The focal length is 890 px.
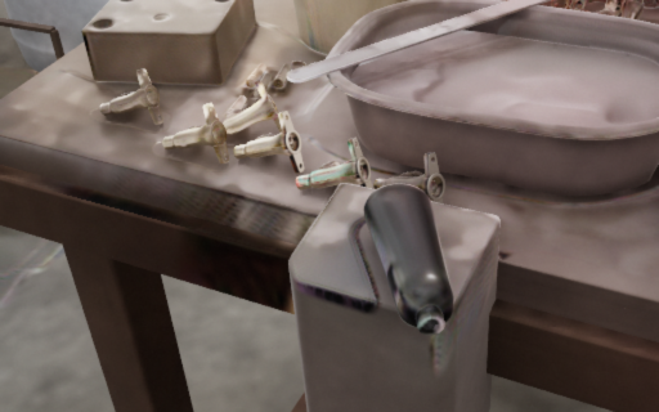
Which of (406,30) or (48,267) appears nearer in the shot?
(406,30)

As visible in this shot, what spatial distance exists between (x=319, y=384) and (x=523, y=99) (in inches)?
7.52

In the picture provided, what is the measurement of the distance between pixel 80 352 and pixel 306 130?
1137 millimetres

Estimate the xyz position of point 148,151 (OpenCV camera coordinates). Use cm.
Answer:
(-11.0, -3.3, 54.2)

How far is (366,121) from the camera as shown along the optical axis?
501 millimetres

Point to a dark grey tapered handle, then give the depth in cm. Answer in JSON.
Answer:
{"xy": [429, 312], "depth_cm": 34.4}

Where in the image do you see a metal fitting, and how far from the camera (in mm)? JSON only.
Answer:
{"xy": [337, 173], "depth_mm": 478}

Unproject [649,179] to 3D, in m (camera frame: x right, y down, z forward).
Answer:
(0.170, -0.014, 0.476)

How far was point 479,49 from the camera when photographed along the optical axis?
1.771ft

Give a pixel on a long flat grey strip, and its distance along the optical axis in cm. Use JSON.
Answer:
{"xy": [376, 50], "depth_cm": 51.2}

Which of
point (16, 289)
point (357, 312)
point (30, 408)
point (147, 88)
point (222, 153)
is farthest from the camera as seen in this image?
point (16, 289)

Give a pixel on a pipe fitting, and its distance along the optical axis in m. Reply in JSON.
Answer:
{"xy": [232, 126], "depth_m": 0.538}

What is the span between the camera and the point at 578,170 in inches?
17.98

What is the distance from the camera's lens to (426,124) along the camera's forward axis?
0.476 meters

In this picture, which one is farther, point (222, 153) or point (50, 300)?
point (50, 300)

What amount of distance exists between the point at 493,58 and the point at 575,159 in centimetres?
10.3

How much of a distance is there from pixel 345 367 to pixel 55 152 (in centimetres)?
24.9

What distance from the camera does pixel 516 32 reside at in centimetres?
55.3

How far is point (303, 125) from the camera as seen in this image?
1.816ft

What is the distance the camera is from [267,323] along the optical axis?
158.4 cm

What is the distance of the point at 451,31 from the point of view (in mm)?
525
